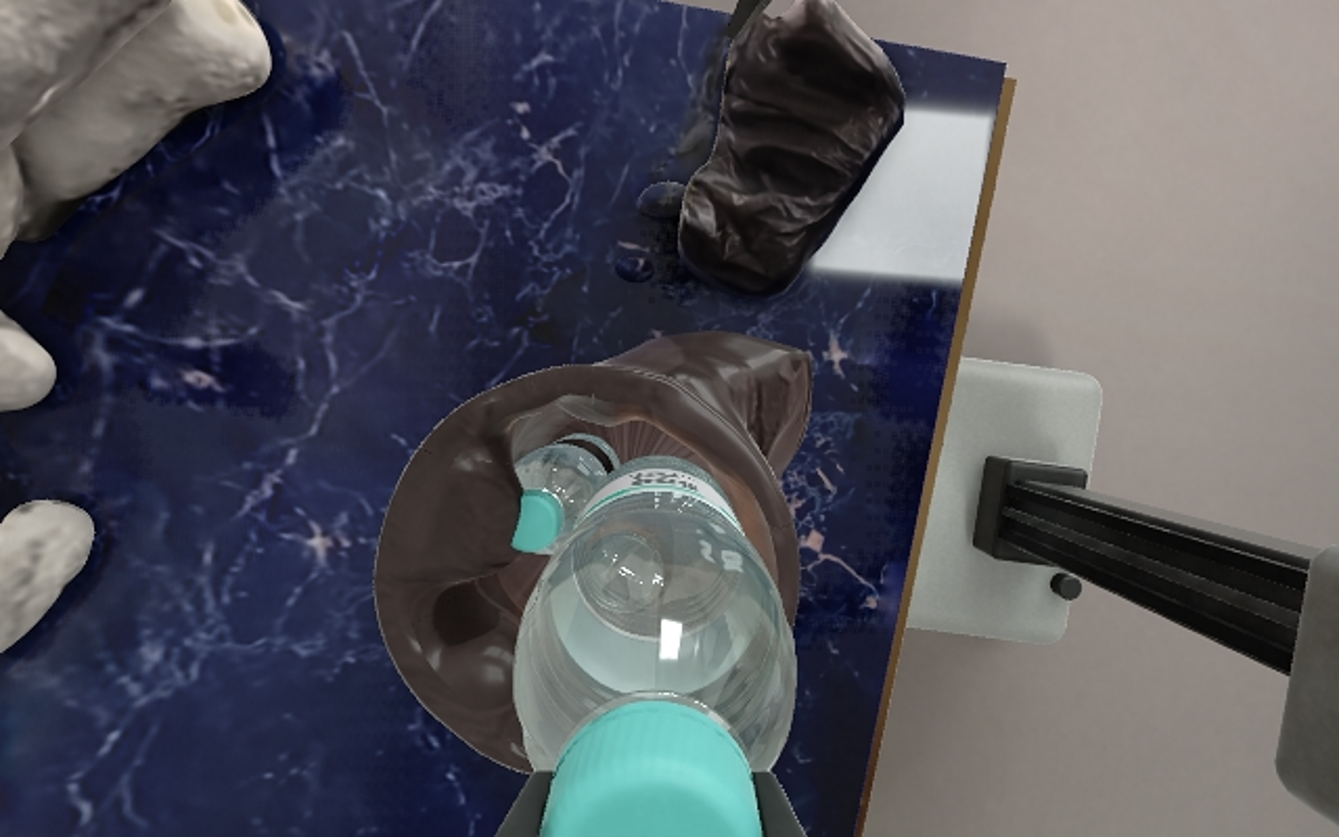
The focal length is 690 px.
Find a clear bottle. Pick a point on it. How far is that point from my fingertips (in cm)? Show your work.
Where the fingertips would meet: pixel (653, 794), depth ≈ 10.9 cm
Clear bottle: pixel (641, 612), depth ≈ 12.6 cm
Ahead = object depth - fingertip depth = 12.6 - 10.9 = 1.7 cm
Right of the fingertips ≈ -0.3 cm
Down from the fingertips ≈ -2.4 cm
Straight-line distance = sqrt(ahead^2 + right^2 + down^2) = sqrt(1.7^2 + (-0.3)^2 + (-2.4)^2) = 3.0 cm
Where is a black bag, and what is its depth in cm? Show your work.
Pixel: (806, 114)
Edges: (693, 273), (855, 25)
Size in pixels = sqrt((855 - 693)^2 + (273 - 25)^2) = 296 px
True size ≈ 22.8 cm
Distance from the camera = focal length * true size / size in pixels = 690 * 22.8 / 296 = 53.1 cm
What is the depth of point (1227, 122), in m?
1.315
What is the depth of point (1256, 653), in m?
0.597
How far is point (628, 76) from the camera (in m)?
0.562
